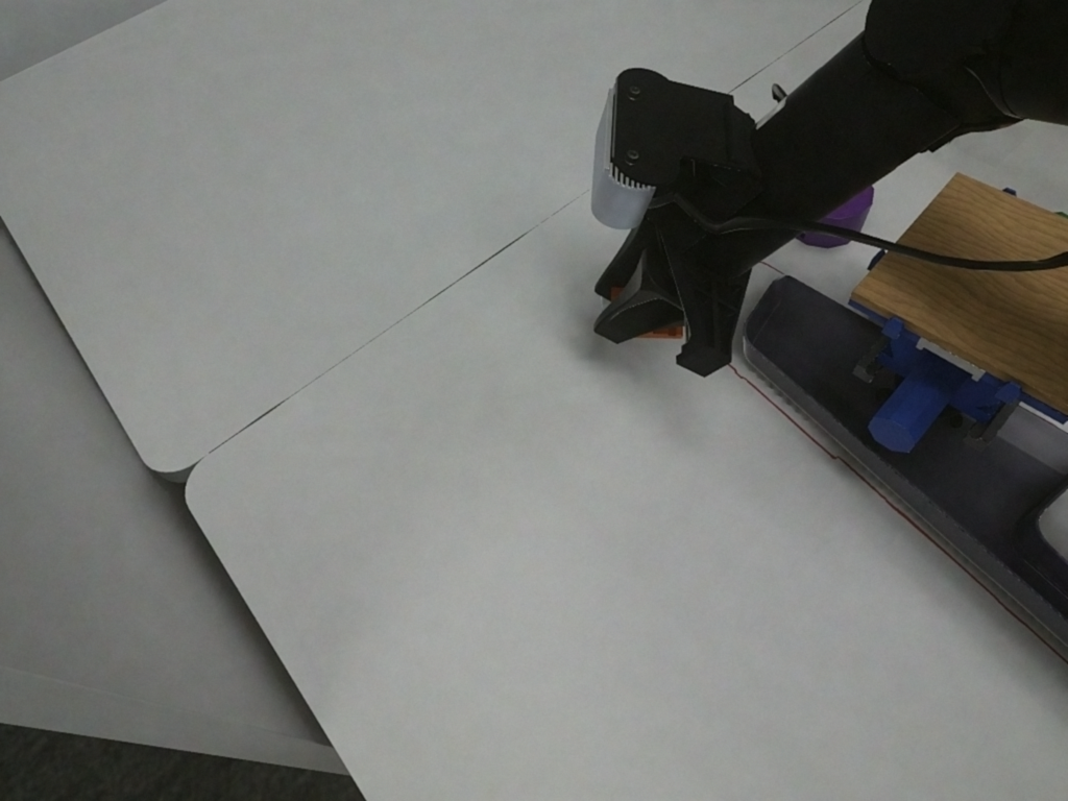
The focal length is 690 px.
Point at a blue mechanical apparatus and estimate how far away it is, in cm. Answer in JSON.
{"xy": [937, 391], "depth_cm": 36.4}
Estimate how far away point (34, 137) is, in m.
0.710
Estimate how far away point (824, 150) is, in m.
0.301
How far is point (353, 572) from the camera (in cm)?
43.8
